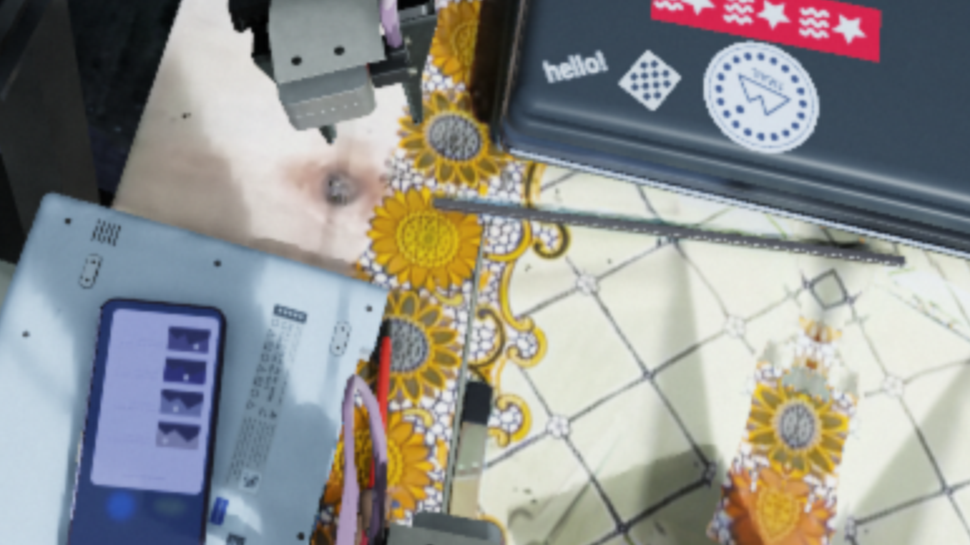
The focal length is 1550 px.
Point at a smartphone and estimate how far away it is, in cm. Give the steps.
Location: (109, 543)
Edge pixels: (80, 437), (216, 451)
Apparent size = √((216 - 80)² + (451 - 437)²) = 137 px
Actual size ≈ 7.9 cm
Distance = focal length × actual size / apparent size = 1550 × 7.9 / 137 = 89.4 cm
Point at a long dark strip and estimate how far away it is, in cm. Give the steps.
Location: (473, 207)
Edge pixels: (434, 202), (906, 262)
Apparent size = √((906 - 434)² + (262 - 202)²) = 476 px
Actual size ≈ 30.1 cm
Distance = focal length × actual size / apparent size = 1550 × 30.1 / 476 = 98.0 cm
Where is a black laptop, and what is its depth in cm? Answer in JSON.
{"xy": [699, 182], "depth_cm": 98.4}
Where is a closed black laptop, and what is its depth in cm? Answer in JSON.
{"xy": [918, 66], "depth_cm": 98.7}
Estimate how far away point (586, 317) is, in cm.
97.1
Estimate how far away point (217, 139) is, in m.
1.02
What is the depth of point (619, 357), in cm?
95.9
